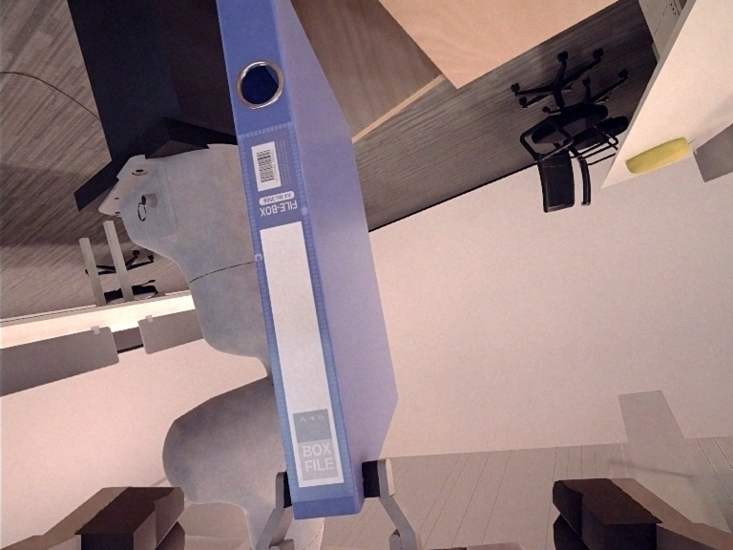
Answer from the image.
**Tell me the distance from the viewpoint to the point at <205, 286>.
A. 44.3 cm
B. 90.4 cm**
A. 44.3 cm

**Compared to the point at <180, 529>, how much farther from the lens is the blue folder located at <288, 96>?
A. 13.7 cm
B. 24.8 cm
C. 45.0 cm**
A. 13.7 cm

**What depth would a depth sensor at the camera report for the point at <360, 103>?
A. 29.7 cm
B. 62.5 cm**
B. 62.5 cm

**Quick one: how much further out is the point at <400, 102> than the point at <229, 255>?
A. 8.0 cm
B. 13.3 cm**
B. 13.3 cm

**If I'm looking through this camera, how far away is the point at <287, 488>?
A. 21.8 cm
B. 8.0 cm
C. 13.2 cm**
A. 21.8 cm

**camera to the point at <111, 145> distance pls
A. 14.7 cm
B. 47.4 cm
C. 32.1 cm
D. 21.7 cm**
B. 47.4 cm

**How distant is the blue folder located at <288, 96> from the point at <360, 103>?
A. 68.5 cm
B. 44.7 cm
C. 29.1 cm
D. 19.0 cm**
B. 44.7 cm

